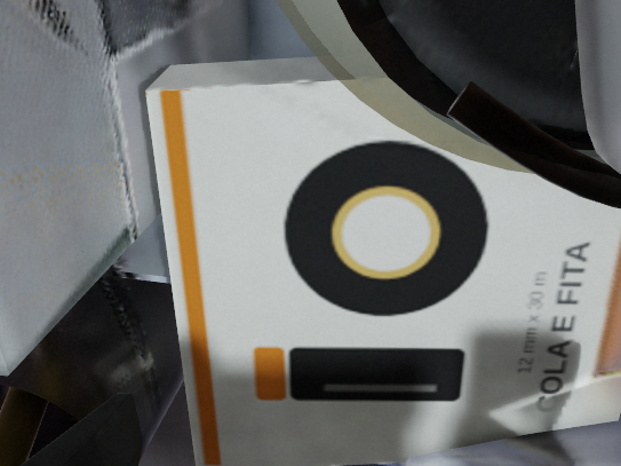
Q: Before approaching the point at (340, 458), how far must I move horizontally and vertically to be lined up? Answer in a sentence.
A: Depth aside, aligning with the point at (340, 458) needs a move of 0.4 inches left and 1.5 inches down.
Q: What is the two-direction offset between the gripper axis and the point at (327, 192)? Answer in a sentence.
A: The horizontal and vertical correction to target the point at (327, 192) is 0.5 inches left and 1.5 inches up.
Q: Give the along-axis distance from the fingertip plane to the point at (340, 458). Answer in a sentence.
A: Measured along the approach axis, the fingertips are short of the point at (340, 458) by 0.9 inches.
